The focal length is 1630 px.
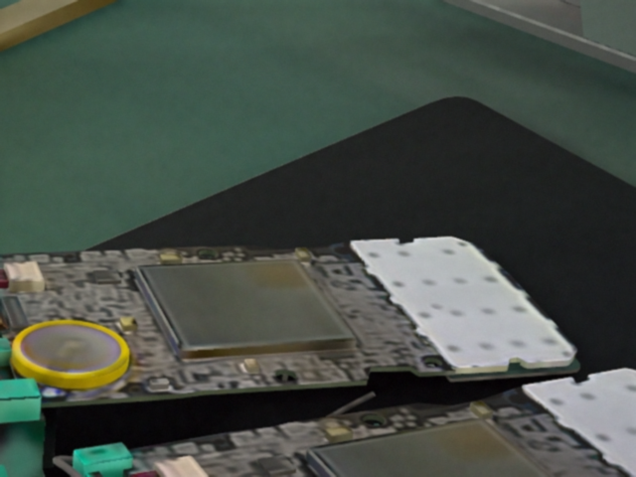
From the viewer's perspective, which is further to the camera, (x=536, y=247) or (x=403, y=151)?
(x=403, y=151)

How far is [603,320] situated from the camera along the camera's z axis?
1.280 ft

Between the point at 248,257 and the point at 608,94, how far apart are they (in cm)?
16.4

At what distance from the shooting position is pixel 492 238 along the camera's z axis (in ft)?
1.41

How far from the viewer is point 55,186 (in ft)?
1.74

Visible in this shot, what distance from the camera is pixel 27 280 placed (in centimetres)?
36.8

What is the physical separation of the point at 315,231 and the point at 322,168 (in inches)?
1.39

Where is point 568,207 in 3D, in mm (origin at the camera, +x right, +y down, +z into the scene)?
(67, -8, 437)

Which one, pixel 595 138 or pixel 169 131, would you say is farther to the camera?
pixel 169 131

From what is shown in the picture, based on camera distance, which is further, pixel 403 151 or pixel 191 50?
pixel 191 50

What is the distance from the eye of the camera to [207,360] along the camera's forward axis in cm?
35.1

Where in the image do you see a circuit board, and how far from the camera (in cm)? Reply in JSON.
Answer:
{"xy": [84, 326], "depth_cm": 35.2}

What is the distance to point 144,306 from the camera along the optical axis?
370 millimetres

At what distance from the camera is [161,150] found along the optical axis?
1.764 ft

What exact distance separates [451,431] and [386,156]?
168 mm

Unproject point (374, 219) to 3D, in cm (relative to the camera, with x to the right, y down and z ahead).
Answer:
(1.5, -0.5, 45.0)

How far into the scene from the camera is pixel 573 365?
376 millimetres

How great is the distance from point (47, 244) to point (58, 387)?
0.17 m
